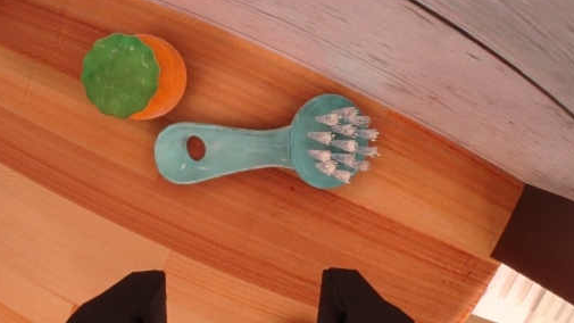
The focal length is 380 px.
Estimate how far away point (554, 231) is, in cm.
13.9
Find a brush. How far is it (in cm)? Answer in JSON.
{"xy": [324, 155], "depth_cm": 14.1}
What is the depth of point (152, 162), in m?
0.175
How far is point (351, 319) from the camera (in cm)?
8.5
